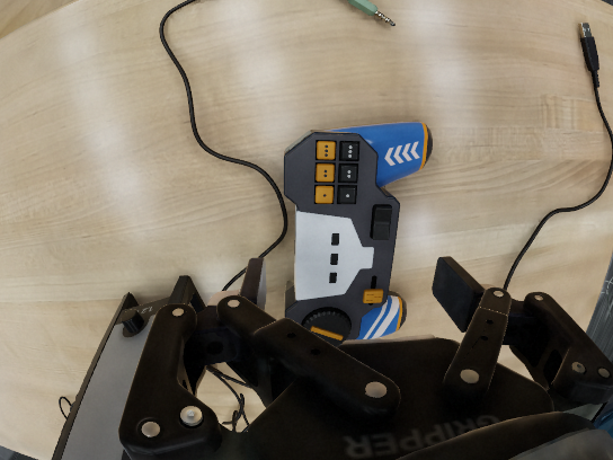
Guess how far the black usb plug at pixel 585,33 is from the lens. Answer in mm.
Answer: About 164 mm.
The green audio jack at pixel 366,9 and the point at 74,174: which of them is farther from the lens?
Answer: That's the point at 74,174.
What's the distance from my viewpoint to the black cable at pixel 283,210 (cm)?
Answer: Depth: 20.1 cm.
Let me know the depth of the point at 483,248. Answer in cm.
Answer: Estimated at 23.5 cm.
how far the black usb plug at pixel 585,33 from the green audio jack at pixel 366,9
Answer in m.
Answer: roughly 0.196 m
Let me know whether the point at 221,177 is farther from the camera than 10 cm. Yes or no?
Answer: Yes.
